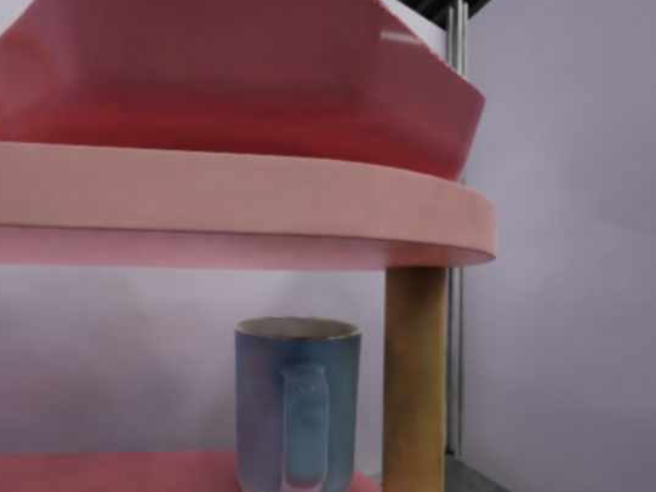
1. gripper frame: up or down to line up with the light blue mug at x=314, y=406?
You'd move up.
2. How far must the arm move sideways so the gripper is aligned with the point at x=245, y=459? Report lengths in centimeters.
Maybe 3.7 cm to the left.
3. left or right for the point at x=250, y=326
Left, that's it.
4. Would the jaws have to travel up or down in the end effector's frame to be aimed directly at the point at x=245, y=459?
Move the gripper down.
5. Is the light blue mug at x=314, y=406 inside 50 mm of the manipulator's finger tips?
yep
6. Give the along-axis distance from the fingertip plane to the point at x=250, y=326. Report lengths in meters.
Roughly 0.110 m.
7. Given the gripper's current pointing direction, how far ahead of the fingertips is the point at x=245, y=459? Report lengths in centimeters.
5.0 cm forward.
